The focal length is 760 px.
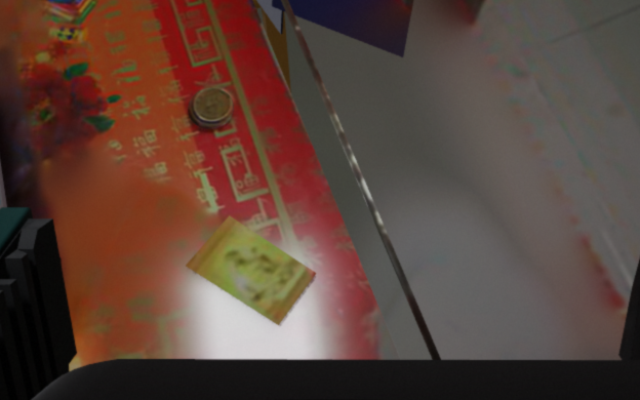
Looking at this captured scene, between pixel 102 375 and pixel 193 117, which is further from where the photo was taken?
pixel 193 117

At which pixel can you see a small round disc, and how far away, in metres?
(208,102), 0.409 metres

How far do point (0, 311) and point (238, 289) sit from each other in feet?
0.947

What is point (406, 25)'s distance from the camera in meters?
0.869

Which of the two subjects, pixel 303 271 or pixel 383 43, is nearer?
pixel 303 271

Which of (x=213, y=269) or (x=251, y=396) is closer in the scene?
(x=251, y=396)

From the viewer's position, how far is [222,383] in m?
0.019

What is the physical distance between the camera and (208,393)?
0.059ft

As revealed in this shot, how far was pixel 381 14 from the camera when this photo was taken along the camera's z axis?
0.835m

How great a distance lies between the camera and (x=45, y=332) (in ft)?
0.331

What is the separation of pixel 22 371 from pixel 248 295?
10.96 inches

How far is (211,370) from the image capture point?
20 millimetres

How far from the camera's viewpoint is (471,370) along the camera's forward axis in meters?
0.020

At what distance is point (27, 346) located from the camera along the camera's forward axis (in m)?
0.093

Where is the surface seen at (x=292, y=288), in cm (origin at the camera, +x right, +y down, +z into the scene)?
(-1.3, 4.4, 37.2)

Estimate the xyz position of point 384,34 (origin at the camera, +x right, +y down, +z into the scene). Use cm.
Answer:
(7.4, -19.0, 87.0)

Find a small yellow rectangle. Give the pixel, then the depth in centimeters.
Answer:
[231, 249], 37.9 centimeters

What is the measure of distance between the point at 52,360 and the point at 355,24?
766mm
